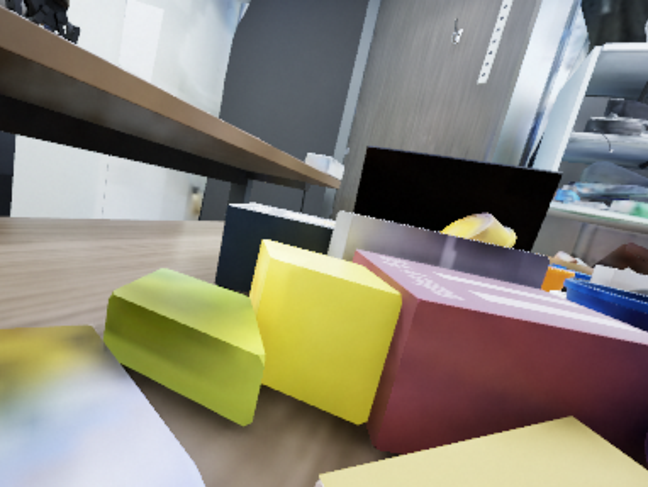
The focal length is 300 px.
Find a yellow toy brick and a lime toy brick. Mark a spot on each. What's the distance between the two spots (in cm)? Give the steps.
Yellow toy brick: at (350, 309), depth ~ 8.1 cm
Lime toy brick: at (178, 323), depth ~ 7.8 cm
Offset in the image plane ~ 4.5 cm
Depth offset = 8.1 - 7.8 = 0.3 cm
Distance = sqrt(offset in the image plane**2 + depth offset**2) = sqrt(4.5**2 + 0.3**2) = 4.5 cm
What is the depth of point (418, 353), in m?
0.071
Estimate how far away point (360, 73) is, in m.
2.012
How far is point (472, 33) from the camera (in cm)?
144.5
